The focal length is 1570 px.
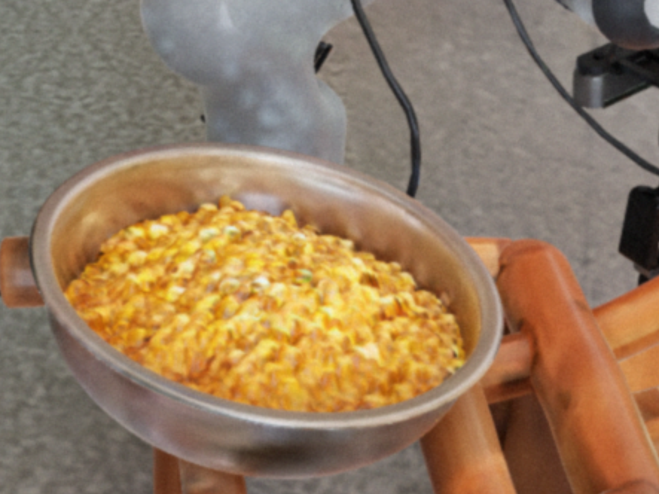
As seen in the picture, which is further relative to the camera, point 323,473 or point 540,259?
point 540,259

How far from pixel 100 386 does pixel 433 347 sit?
168 millimetres

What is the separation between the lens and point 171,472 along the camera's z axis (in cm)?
95.4

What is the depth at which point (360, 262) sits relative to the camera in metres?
0.791

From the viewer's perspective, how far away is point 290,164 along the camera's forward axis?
2.780 feet

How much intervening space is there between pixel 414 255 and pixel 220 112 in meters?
0.372

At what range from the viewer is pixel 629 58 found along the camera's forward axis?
1.130 m

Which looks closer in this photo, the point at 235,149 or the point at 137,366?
the point at 137,366

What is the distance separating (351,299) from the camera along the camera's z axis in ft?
2.499

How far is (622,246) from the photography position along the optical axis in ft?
3.727

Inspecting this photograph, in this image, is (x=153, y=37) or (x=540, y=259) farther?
(x=153, y=37)

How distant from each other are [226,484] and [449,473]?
10.6cm

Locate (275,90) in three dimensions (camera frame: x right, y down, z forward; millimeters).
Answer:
(-39, -113, 1134)

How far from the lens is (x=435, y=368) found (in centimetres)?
74.9

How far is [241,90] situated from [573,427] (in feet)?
1.460

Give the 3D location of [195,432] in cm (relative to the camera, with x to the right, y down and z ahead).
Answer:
(-5.8, 8.0, 68.1)

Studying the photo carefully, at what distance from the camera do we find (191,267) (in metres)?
0.770

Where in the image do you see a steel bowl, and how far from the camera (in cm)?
(226, 423), 67.5 cm
